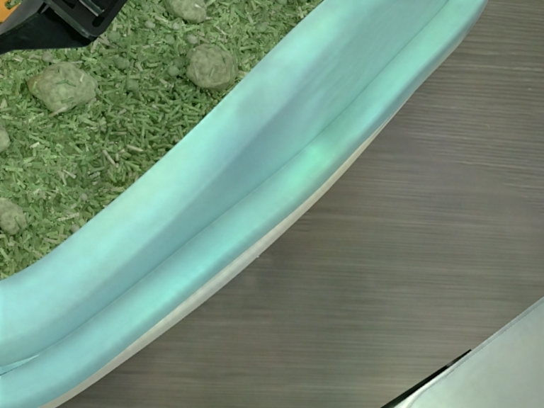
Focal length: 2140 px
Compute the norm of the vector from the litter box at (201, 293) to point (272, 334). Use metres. 0.121 meters
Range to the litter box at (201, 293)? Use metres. 0.912 meters
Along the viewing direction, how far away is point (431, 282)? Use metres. 1.079 meters
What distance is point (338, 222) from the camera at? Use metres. 1.080 meters
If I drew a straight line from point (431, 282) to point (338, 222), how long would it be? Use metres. 0.055 meters
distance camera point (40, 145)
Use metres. 1.020 meters
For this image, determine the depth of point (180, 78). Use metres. 1.077 meters
